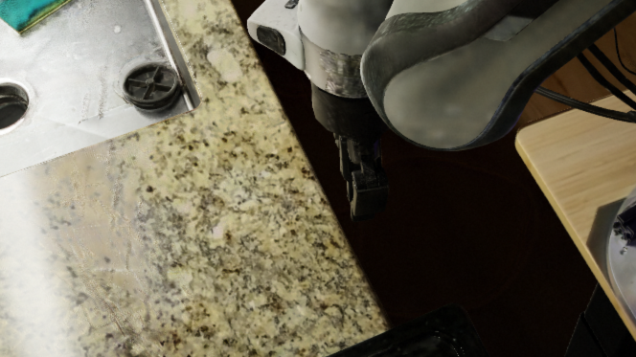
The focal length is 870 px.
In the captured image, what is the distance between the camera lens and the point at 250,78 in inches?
44.24

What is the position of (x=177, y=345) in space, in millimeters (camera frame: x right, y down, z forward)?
(-148, 177, 926)

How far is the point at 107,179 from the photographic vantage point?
41.37 inches

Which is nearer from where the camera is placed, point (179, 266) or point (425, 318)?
point (425, 318)

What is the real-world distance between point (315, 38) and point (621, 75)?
0.713ft

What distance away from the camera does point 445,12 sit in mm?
482

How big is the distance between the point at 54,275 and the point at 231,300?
0.672 ft

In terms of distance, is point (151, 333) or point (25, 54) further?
point (25, 54)

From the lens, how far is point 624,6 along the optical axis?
0.433 metres

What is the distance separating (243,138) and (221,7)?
229mm

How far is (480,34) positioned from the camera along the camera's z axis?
1.527 feet

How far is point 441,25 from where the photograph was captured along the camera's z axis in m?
0.478

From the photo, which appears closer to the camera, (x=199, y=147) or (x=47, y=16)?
(x=199, y=147)

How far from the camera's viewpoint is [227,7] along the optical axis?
1.198 m

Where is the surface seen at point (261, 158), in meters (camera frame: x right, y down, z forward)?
(-0.069, -0.024, 1.053)

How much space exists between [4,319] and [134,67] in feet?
1.587

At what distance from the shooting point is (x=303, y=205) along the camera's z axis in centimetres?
101.2

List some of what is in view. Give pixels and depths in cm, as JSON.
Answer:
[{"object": "black sink stopper", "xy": [139, 88], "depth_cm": 131.1}]
